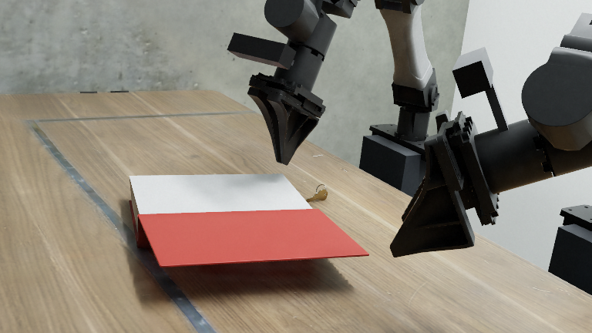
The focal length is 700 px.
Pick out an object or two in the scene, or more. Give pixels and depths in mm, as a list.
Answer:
- notebook (232,208): 896 mm

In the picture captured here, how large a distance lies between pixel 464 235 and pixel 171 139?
0.78 meters

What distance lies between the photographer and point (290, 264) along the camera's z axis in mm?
840

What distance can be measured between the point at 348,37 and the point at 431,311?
124.0 cm

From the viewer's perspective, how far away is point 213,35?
1697 mm

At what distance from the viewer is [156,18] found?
1612 mm

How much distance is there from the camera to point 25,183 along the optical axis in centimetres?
100.4

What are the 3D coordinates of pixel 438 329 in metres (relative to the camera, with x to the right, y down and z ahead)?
(0.149, 0.170, 0.729)

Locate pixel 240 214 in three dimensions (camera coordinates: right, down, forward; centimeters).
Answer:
(-6.9, 6.0, 86.4)

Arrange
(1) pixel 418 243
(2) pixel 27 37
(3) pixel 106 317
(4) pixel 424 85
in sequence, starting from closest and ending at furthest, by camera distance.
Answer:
(1) pixel 418 243 < (3) pixel 106 317 < (4) pixel 424 85 < (2) pixel 27 37

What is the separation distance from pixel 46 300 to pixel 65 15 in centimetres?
96.0

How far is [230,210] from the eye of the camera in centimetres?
88.8

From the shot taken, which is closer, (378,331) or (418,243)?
(418,243)

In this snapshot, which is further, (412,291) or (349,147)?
(349,147)

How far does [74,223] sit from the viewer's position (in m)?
0.89

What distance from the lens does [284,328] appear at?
0.70 metres

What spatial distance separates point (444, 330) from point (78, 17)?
3.710 ft

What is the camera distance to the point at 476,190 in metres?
0.61
